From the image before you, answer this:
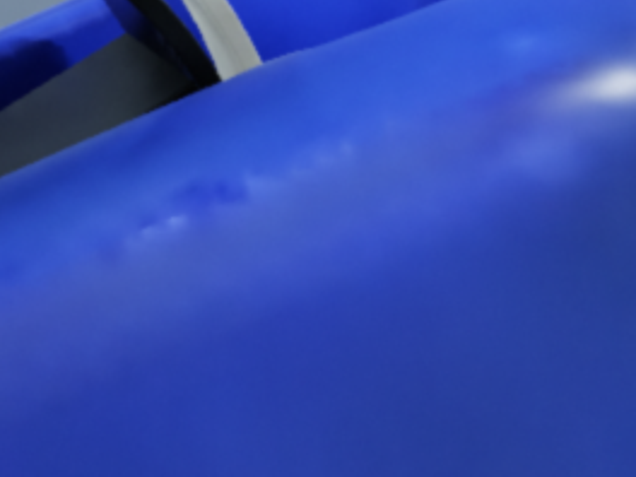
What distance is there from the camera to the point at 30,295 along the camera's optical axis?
31.9cm

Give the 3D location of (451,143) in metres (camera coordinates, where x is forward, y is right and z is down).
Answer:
(0.325, 0.010, -0.007)

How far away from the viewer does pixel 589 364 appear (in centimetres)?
32.9

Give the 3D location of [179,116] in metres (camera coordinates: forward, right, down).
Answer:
(0.329, -0.011, -0.010)

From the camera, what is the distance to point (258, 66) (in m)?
0.334

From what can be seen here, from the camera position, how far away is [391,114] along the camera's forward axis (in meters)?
0.326

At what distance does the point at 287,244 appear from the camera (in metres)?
0.322

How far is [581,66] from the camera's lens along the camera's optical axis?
0.328 metres

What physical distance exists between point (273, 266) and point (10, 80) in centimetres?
5.0

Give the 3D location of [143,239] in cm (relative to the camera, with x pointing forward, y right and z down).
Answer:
(32.1, -1.3, 0.0)

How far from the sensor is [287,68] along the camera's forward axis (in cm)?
33.1

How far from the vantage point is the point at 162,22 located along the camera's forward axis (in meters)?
0.334

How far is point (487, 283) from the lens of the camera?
326 millimetres
